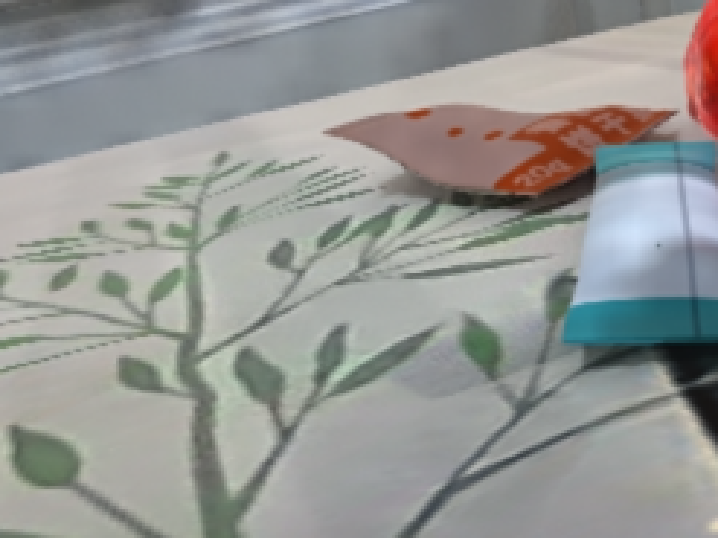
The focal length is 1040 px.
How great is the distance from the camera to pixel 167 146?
0.408m

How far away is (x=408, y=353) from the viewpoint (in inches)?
6.08

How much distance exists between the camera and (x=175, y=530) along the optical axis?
0.402ft

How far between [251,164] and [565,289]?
0.184 m

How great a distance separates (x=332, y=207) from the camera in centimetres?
25.1

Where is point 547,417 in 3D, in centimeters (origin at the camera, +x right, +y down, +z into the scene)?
(2.3, 1.8, 12.4)

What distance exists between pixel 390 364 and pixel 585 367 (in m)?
0.030

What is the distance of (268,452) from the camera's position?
0.444 feet

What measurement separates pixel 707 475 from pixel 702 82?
12.9 centimetres

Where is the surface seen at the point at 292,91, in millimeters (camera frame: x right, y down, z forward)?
(-41, -120, 718)

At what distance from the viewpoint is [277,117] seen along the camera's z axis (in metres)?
0.420

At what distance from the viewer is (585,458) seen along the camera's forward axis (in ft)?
0.370

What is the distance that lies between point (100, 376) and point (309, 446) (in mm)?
54

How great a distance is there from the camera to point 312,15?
717mm
